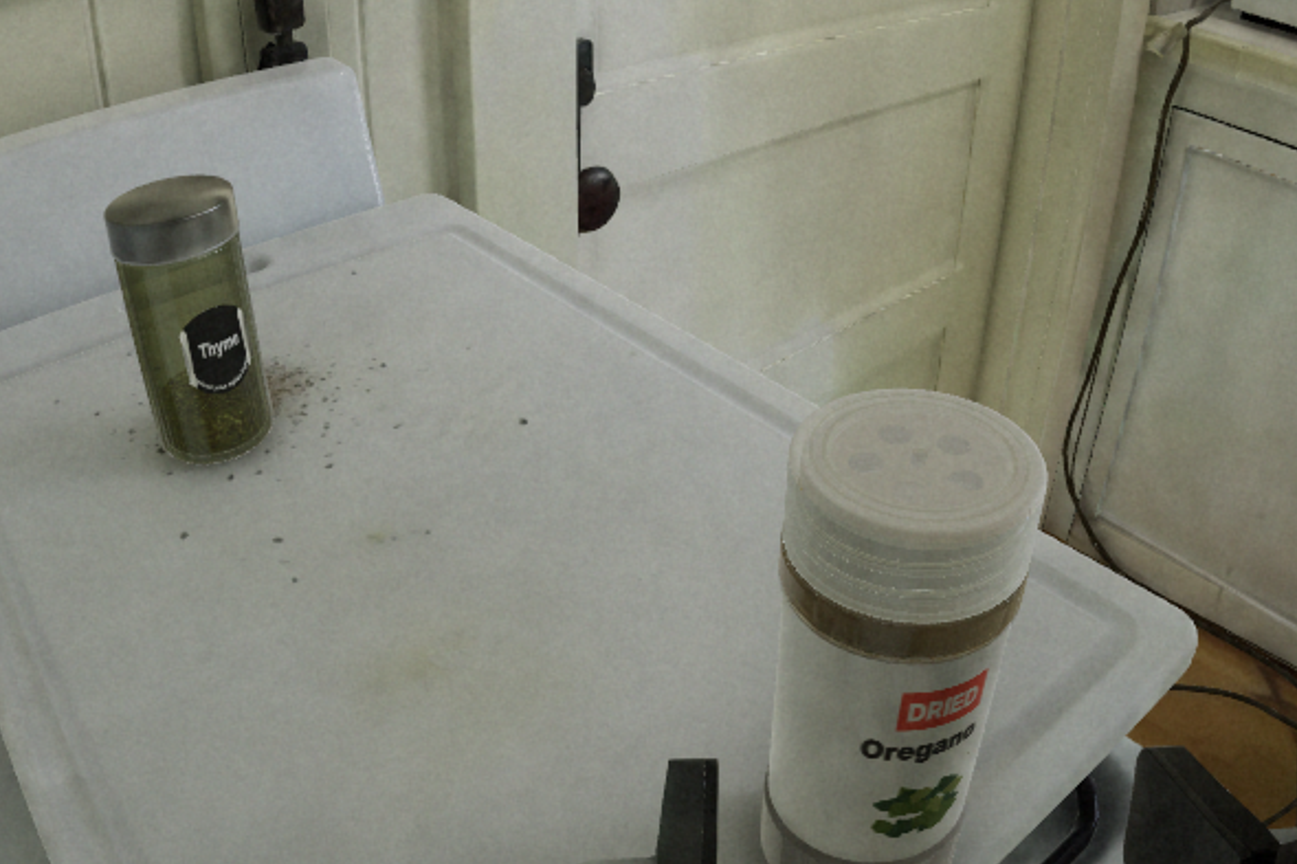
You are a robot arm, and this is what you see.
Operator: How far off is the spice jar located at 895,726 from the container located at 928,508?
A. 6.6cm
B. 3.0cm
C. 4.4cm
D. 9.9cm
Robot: C.
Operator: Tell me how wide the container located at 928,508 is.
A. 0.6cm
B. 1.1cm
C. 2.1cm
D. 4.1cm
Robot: D.
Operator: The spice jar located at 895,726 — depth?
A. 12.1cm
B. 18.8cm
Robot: B.
